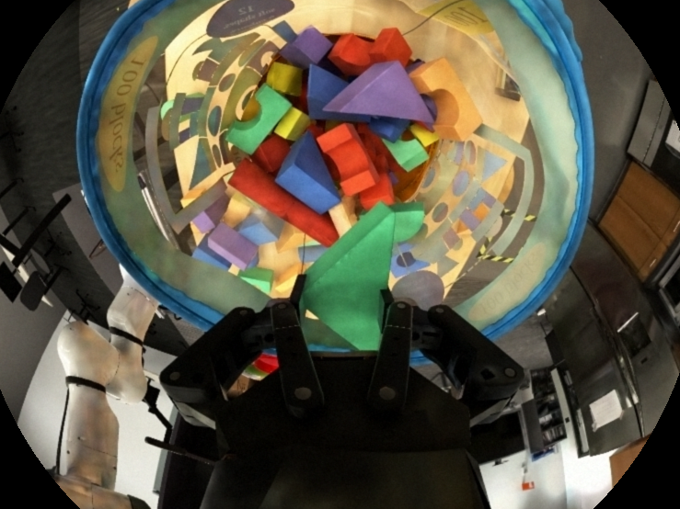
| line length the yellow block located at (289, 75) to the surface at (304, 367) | 28 centimetres |
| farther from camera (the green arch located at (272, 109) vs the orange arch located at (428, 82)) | the green arch |
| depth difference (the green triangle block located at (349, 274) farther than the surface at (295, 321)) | 3 centimetres |
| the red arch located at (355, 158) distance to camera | 27 centimetres |
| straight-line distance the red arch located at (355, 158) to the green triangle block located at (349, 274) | 18 centimetres |
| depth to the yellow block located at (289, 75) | 23 centimetres |
